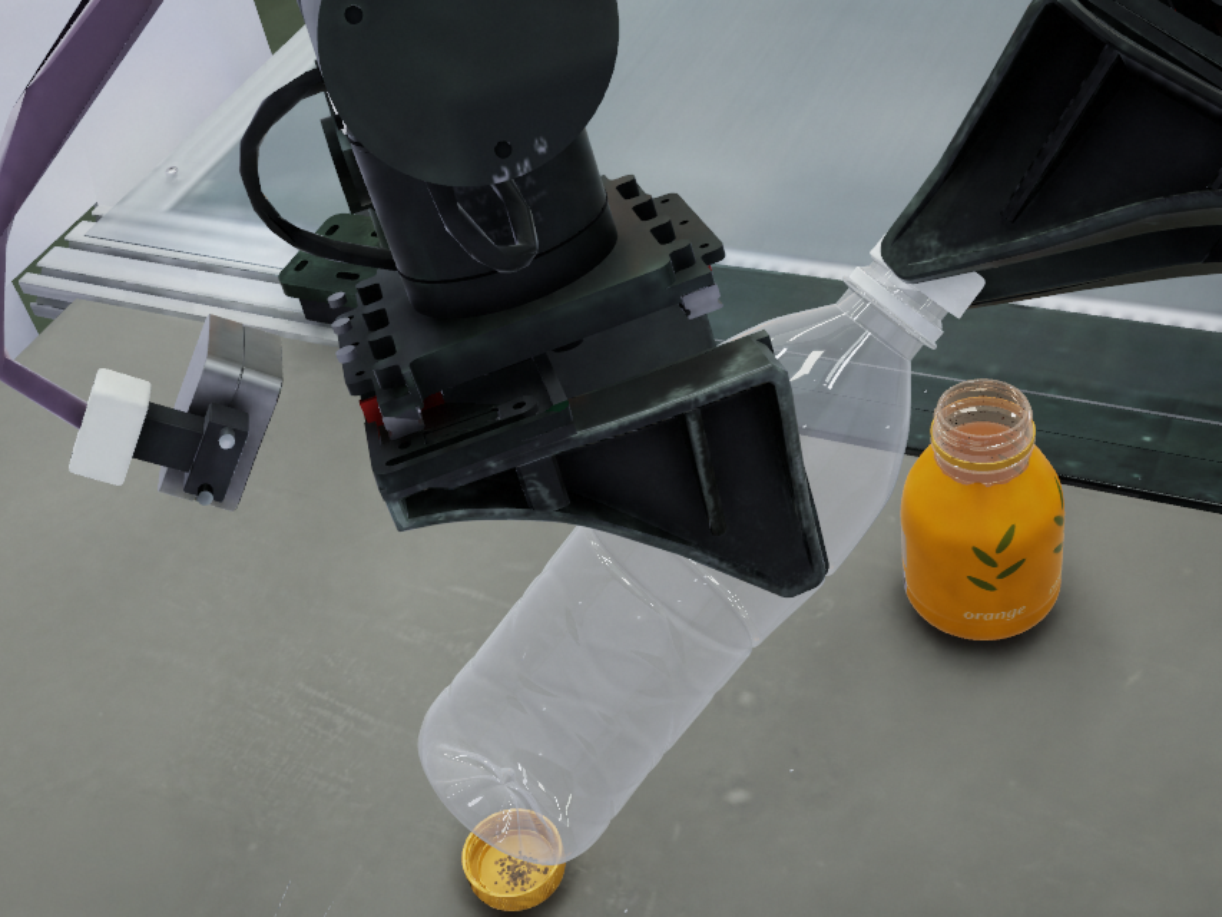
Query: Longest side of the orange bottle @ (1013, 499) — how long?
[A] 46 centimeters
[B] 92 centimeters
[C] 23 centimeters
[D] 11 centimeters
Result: [D]
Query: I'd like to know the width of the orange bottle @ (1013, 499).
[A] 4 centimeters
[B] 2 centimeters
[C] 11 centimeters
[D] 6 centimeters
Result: [D]
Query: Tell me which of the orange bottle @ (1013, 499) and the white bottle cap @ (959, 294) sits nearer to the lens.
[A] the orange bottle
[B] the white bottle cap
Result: [B]
